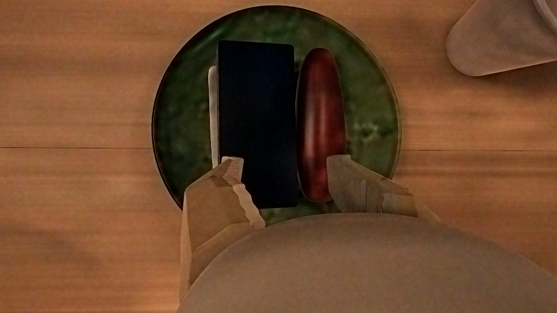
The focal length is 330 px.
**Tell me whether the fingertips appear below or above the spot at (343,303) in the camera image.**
above

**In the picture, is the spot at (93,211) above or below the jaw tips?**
below

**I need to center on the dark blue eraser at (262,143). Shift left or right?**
left

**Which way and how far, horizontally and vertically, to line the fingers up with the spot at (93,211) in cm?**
left: 17.6 centimetres, down: 7.3 centimetres

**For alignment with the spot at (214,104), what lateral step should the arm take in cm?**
left: 5.8 centimetres

